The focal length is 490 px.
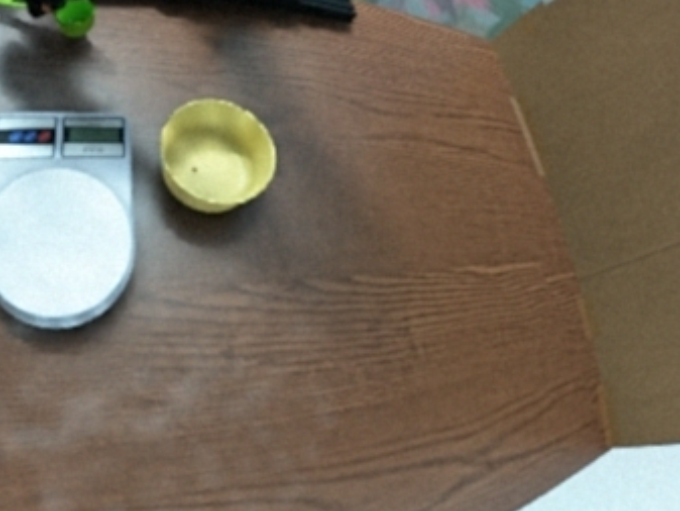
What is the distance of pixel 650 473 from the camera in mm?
545

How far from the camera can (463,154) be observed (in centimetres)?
73.3

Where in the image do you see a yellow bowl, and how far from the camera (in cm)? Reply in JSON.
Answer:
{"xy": [231, 178], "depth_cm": 51.4}

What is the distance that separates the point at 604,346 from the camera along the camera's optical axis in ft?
2.458

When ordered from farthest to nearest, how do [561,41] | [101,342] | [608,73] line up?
[561,41], [608,73], [101,342]

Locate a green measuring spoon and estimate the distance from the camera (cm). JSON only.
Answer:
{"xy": [75, 17], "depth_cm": 46.0}

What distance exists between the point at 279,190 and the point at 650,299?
0.604m

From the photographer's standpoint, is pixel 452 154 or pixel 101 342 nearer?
pixel 101 342

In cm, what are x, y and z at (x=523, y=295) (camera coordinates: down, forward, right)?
(6.0, 70.2, 27.9)

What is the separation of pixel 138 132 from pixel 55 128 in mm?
93

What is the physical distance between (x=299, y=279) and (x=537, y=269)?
0.423 meters

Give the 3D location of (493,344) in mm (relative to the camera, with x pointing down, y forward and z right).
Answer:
(120, 639, 211)

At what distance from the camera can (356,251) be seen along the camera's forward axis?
57.1 centimetres

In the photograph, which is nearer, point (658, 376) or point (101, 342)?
point (101, 342)

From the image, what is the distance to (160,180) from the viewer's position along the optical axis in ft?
1.563

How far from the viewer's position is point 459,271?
2.121 ft

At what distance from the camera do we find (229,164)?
519mm

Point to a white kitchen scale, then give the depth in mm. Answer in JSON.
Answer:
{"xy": [27, 251], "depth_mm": 356}

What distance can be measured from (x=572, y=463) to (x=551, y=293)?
27.5 cm

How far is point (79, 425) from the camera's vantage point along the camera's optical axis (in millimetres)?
366
